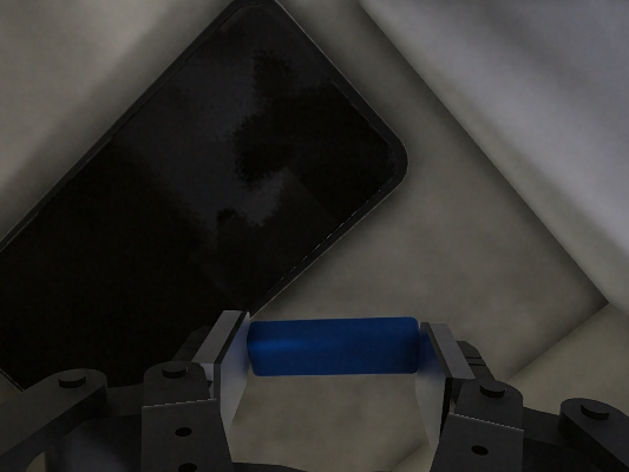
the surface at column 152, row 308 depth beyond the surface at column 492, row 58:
85 millimetres
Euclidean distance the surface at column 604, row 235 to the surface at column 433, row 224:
65 millimetres
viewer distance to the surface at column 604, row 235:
125 millimetres
